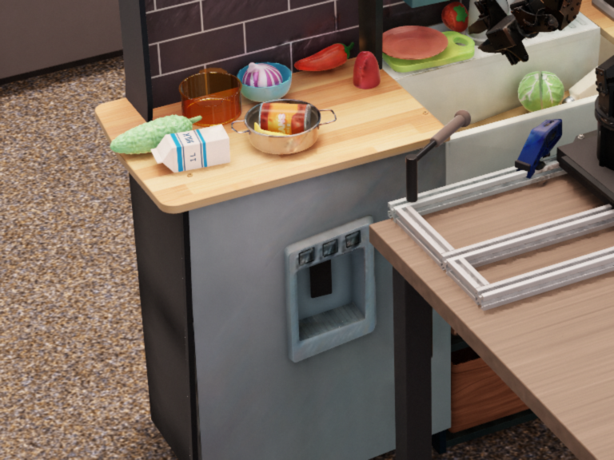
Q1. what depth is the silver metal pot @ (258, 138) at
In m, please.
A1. Approx. 2.81 m

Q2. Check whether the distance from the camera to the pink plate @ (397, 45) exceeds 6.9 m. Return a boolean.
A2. False

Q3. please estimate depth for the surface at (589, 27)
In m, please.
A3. Approx. 3.08 m

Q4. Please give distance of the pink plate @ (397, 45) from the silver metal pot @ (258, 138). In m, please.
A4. Approx. 0.31 m

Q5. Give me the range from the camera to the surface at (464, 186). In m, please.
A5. Approx. 2.70 m

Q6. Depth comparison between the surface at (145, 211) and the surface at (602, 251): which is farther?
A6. The surface at (145, 211)

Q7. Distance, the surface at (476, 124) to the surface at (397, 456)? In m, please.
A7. Approx. 0.51 m

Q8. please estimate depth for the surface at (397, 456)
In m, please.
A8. Approx. 2.82 m

